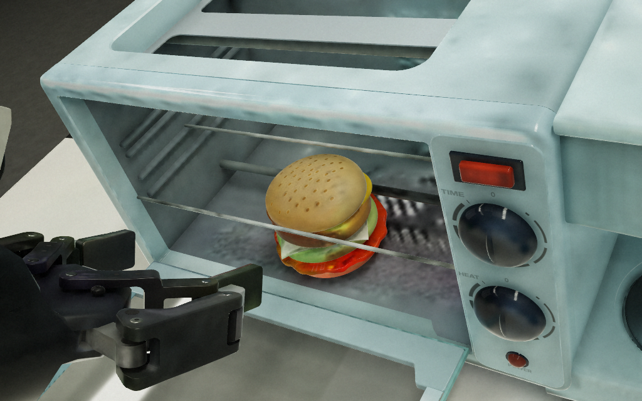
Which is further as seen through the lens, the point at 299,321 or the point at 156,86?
the point at 299,321

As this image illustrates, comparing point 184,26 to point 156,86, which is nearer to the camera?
point 156,86

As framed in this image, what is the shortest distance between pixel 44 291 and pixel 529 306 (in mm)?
220

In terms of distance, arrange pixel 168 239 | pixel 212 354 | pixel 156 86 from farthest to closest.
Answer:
1. pixel 168 239
2. pixel 156 86
3. pixel 212 354

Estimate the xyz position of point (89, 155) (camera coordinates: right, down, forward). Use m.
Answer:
(-0.152, -0.029, 0.472)

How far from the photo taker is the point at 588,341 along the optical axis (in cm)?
38.4

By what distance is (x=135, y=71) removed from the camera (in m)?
0.405

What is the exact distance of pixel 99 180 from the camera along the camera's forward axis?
1.603 ft

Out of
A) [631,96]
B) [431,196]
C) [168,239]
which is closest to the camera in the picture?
[631,96]

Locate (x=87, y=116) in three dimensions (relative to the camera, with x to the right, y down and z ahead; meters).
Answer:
(-0.150, -0.054, 0.462)

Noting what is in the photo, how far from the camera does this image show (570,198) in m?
0.303

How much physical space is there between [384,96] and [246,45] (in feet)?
0.569

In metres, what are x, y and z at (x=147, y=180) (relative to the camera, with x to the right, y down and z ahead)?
(-0.124, -0.014, 0.516)

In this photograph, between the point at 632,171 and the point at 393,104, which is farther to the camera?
the point at 393,104

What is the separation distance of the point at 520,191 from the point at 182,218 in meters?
0.317

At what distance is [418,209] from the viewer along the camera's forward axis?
19.86 inches

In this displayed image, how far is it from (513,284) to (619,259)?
111 mm

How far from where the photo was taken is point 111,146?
0.483 meters

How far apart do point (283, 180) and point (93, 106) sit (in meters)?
0.131

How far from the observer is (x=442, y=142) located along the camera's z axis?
302 millimetres

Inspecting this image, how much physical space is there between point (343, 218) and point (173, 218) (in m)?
0.158

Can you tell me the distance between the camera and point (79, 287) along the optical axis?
0.307 metres

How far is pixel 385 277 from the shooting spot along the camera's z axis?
465 mm
